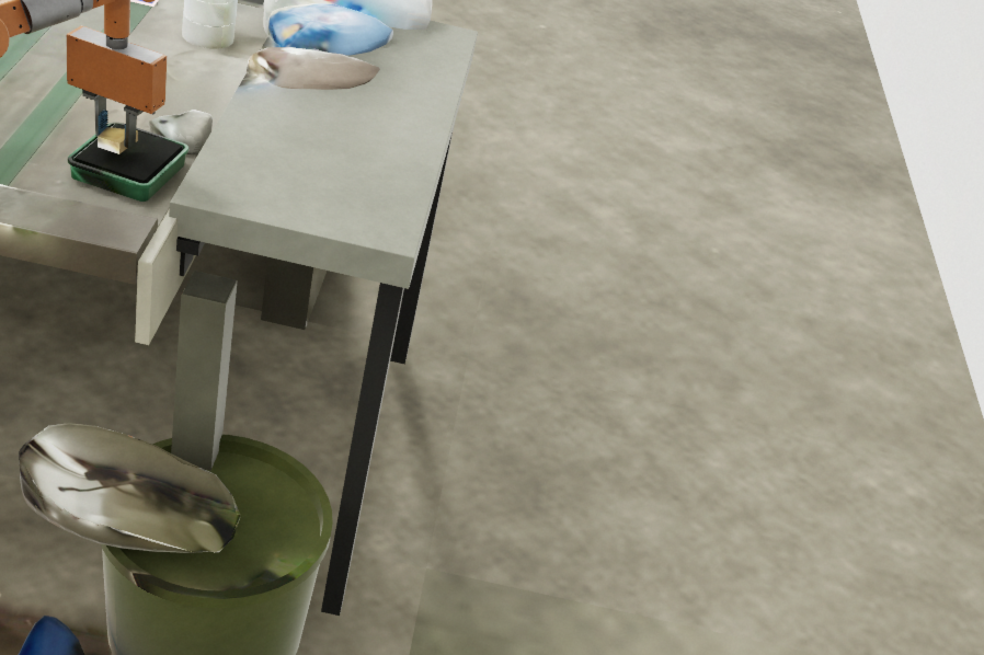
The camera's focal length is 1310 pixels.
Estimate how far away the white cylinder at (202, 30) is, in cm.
262.0
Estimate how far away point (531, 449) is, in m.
3.30
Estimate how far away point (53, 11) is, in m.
1.90
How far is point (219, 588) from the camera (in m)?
2.34
